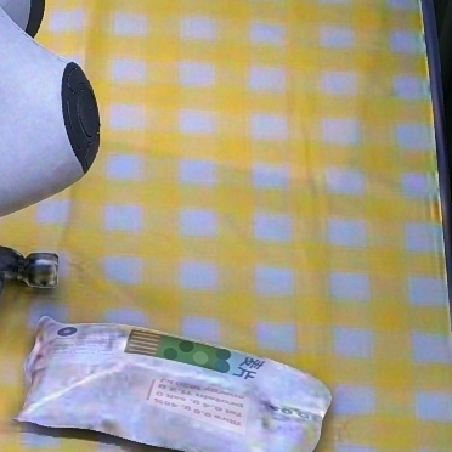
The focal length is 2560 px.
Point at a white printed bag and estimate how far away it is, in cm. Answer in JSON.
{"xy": [191, 407], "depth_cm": 178.2}
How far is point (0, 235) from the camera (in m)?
1.92
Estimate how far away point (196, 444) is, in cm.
177.0
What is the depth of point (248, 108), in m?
2.03
